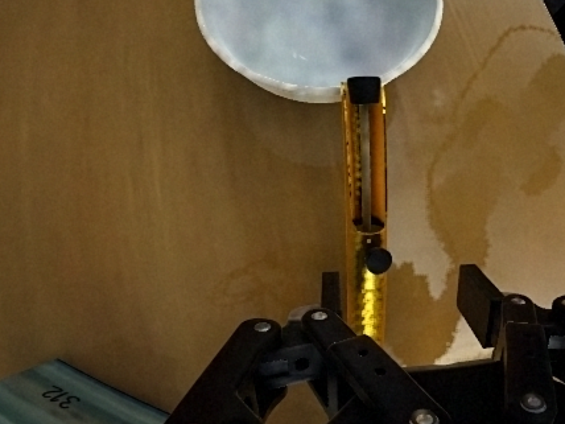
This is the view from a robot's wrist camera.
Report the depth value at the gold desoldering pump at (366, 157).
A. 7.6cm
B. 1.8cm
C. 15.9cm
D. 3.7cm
C
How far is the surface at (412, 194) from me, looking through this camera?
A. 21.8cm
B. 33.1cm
A
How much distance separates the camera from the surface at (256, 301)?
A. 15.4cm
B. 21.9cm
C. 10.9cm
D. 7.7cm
B
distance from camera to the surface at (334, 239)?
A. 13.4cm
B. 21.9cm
B
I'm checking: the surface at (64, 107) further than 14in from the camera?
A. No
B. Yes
A
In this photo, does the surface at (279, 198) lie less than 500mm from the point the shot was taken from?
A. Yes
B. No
A
